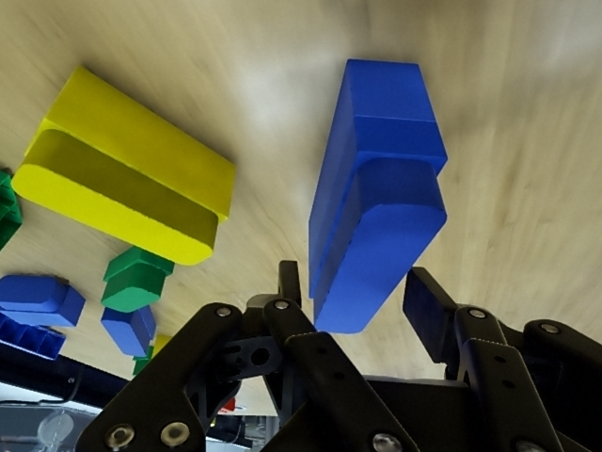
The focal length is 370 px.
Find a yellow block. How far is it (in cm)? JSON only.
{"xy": [178, 181], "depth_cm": 18.3}
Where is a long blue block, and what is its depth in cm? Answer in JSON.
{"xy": [379, 193], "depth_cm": 11.8}
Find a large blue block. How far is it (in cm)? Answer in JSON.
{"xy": [375, 83], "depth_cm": 14.9}
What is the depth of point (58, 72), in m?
0.175
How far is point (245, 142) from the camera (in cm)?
20.4
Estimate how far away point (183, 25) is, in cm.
15.3
